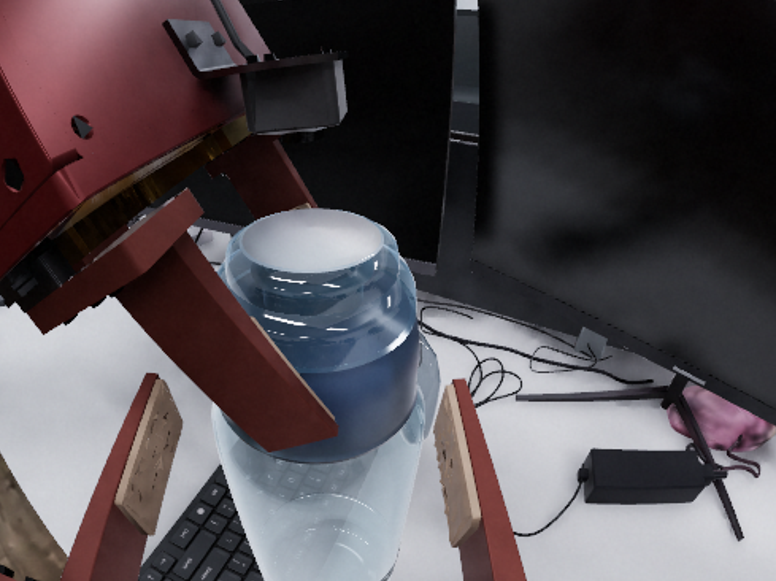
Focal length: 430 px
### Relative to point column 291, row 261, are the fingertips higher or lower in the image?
The fingertips are lower in the image.

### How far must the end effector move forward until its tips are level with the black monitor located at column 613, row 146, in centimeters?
26.5 centimeters forward.

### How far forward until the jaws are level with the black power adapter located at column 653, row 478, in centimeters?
Looks like 5.7 centimeters.

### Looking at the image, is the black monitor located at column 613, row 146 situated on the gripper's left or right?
It's right for the black monitor located at column 613, row 146.

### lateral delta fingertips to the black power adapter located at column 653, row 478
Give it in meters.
It comes to 0.318 meters right.

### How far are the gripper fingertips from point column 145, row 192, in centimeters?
Distance is 7.1 centimeters.

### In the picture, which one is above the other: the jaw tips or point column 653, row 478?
The jaw tips appear above point column 653, row 478 in the picture.

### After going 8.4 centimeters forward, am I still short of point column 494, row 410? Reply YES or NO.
YES.

